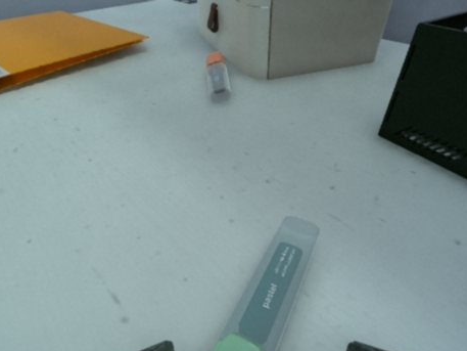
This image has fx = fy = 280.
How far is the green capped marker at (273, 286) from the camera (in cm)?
13.2
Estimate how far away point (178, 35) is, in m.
0.520
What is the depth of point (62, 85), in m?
0.358
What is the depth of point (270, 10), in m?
0.314
